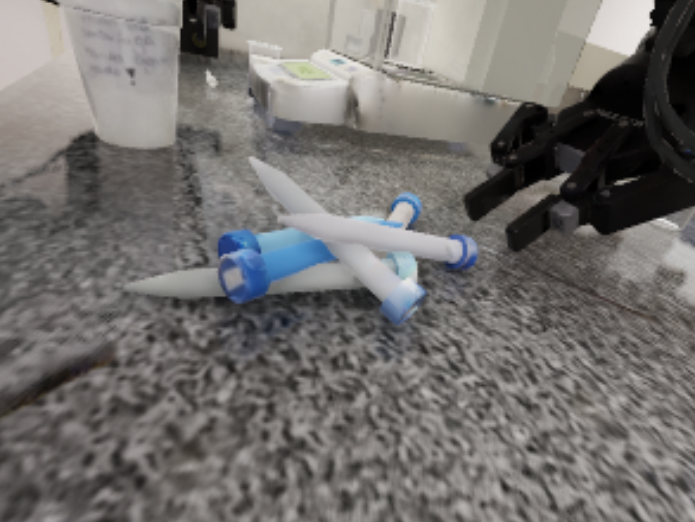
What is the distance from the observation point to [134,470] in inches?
4.51

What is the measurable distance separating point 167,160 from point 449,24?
18.98 inches

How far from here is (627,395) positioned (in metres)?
0.16

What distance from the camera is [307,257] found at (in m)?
0.18

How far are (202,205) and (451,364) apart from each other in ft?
0.61

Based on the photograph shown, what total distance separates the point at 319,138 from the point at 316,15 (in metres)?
0.46

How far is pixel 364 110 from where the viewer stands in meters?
0.43

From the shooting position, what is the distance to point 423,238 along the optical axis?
0.21 meters

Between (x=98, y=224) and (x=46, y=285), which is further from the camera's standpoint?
(x=98, y=224)

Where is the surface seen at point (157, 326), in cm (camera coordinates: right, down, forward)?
(-7.4, 2.6, 16.2)

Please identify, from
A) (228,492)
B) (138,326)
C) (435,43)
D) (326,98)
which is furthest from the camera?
(435,43)

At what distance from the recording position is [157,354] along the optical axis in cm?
15.0

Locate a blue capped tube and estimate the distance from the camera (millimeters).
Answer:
[349, 231], 182 millimeters

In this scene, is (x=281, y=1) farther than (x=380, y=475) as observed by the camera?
Yes

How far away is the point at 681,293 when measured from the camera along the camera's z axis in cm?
25.7

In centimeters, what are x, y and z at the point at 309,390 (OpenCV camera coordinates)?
(-1.2, 4.8, 14.4)

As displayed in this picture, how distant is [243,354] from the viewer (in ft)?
0.51

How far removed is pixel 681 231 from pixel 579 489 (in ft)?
1.39
